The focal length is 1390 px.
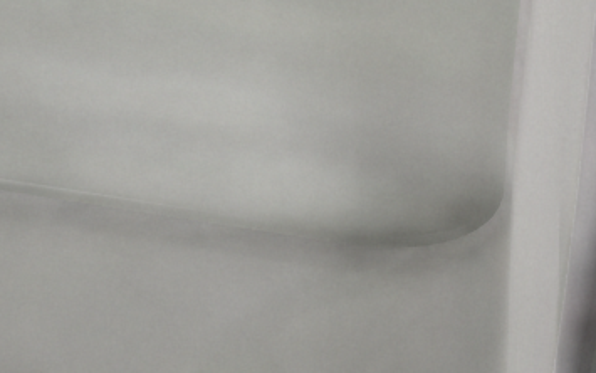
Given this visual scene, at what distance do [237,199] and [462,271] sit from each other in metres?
0.051

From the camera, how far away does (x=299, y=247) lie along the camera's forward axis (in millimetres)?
311

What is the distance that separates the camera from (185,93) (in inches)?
10.68

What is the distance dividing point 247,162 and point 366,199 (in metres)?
0.026

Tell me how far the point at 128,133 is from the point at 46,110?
17mm

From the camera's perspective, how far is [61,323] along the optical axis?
0.308 meters

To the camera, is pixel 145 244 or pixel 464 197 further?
pixel 145 244

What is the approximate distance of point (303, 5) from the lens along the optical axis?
0.238 metres

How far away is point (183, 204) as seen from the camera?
0.312 metres

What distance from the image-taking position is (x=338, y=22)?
0.788 feet

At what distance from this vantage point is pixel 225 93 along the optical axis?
26.8cm

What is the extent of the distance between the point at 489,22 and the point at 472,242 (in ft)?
0.241

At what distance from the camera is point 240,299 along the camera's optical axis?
0.307 metres

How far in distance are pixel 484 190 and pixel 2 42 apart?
98 millimetres

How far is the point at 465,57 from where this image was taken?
9.49 inches

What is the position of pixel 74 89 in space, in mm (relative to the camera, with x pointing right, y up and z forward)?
(-44, 19, 279)

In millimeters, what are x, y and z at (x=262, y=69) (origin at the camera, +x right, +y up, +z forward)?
(-6, 22, 258)

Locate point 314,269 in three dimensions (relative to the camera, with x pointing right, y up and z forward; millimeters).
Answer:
(4, -18, 309)

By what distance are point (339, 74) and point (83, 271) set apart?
8.9cm
